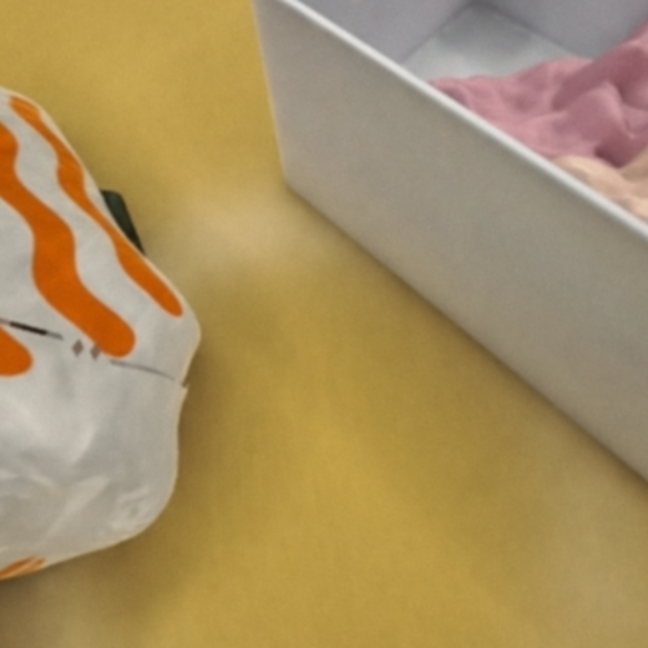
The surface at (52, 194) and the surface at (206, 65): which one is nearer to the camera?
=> The surface at (52, 194).
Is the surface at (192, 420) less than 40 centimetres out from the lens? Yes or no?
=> Yes.
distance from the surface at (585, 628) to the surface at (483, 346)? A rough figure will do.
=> Around 15 centimetres.
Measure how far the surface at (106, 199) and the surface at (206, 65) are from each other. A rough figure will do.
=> Around 18 centimetres.
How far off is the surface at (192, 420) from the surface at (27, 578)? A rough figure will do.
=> Around 12 centimetres.
